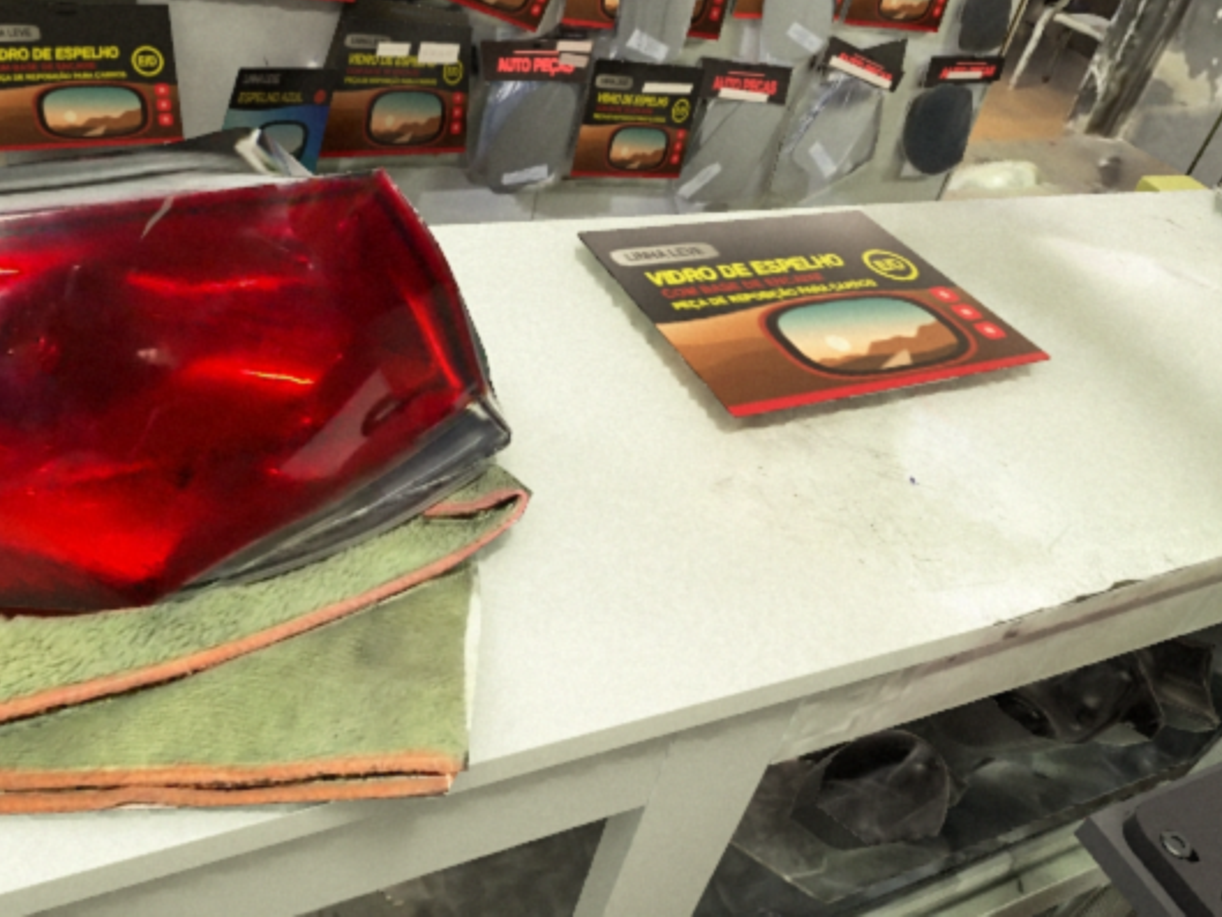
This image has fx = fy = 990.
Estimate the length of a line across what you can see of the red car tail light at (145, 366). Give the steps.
Real size ≈ 16.5 cm
Opposite edges: (111, 150), (183, 598)
Apparent size = √((183 - 111)² + (598 - 150)²) = 454 px
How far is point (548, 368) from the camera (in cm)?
54.3
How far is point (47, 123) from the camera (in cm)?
129.2
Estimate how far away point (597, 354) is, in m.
0.561
